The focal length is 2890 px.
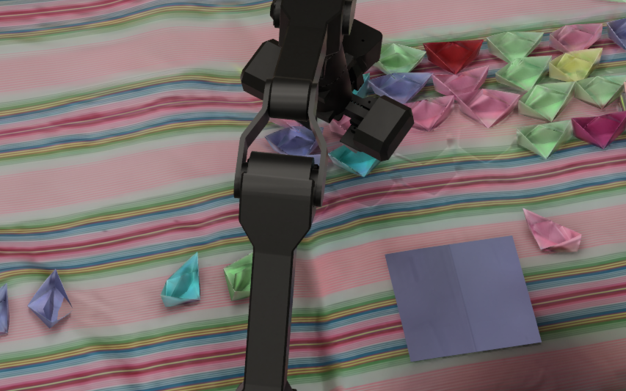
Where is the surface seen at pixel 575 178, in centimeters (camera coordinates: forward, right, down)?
(318.5, 28.9, -1.9)

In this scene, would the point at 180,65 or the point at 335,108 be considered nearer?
the point at 335,108

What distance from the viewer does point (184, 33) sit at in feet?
10.851

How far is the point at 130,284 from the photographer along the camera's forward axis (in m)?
3.076

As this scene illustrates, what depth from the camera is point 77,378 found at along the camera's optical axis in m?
2.996

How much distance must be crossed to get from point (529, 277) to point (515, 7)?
384 millimetres

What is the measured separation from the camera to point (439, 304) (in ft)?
10.058

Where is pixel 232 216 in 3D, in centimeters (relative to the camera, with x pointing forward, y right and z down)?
(313.4, -8.7, 2.2)

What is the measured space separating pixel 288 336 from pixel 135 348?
29.5 cm

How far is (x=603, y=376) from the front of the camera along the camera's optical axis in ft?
9.936

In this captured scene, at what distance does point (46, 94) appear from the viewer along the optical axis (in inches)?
127.60

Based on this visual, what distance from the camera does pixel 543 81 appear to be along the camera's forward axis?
3.260 meters

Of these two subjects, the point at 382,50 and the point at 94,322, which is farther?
the point at 382,50

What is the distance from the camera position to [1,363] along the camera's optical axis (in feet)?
9.880

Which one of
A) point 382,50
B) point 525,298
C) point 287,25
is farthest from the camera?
point 382,50

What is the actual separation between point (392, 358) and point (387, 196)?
215 millimetres

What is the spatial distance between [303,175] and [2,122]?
0.621 metres
